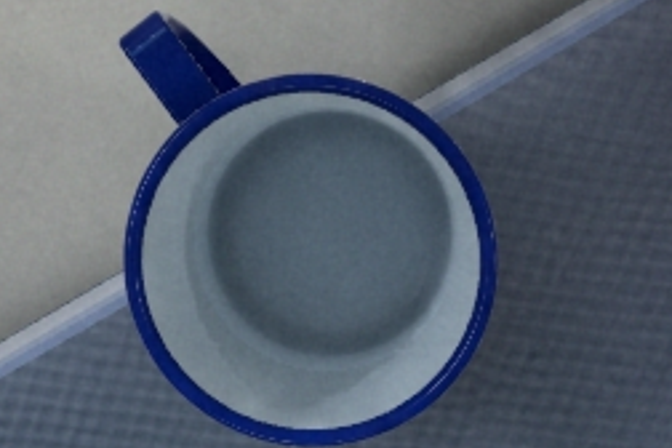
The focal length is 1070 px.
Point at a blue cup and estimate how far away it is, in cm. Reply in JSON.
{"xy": [262, 281], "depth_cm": 29.4}
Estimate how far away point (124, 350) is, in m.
0.301
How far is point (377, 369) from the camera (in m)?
0.258
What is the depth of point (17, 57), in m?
0.308
